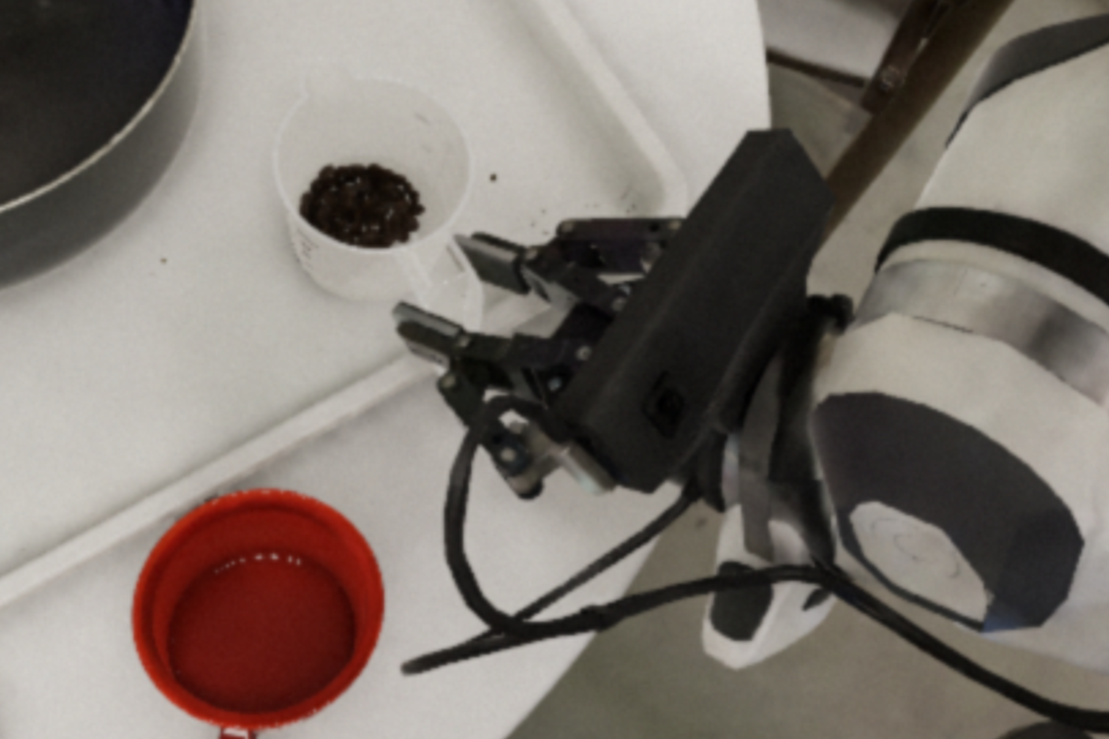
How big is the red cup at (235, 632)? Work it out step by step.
Physical size: about 9.2 cm
Endpoints: (171, 702), (345, 515)
Apparent size = sqrt((345 - 171)^2 + (702 - 515)^2) = 255 px
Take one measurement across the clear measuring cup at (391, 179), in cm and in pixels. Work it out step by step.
Physical size: about 10.2 cm
Endpoints: (359, 299), (417, 84)
Apparent size = sqrt((417 - 359)^2 + (299 - 84)^2) = 223 px
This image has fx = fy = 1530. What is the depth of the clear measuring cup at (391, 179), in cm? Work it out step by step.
Distance = focal length * physical size / apparent size = 1530 * 10.2 / 223 = 70.0 cm
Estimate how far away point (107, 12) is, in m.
0.727
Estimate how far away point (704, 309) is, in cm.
49.9
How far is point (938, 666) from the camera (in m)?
1.527
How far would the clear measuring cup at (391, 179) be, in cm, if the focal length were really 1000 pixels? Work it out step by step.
Distance = focal length * physical size / apparent size = 1000 * 10.2 / 223 = 45.7 cm
